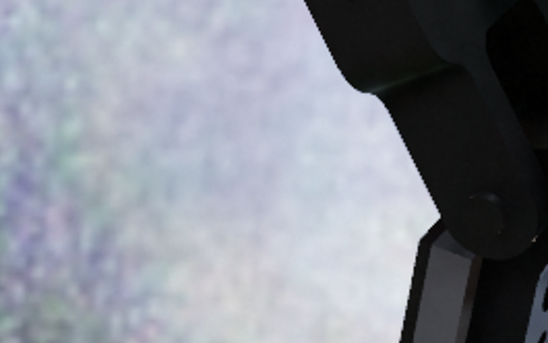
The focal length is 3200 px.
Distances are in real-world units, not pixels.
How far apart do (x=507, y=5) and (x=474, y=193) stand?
0.071 ft

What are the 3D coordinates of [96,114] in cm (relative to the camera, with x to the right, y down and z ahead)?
(-2.6, -0.8, 46.4)

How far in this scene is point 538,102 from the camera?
14.49 inches

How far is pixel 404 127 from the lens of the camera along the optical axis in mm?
356

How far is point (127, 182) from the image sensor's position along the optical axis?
460mm

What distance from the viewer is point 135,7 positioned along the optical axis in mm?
471

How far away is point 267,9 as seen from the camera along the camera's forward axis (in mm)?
470

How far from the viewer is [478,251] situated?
1.177 feet

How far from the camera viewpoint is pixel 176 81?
1.528 ft

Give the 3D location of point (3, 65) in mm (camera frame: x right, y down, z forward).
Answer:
(-40, -16, 469)

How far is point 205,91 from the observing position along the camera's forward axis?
0.47m

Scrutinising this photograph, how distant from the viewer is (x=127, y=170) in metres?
0.46

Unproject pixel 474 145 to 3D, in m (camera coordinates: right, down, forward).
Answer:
(0.022, -0.003, 0.353)

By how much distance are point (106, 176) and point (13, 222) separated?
0.59 inches
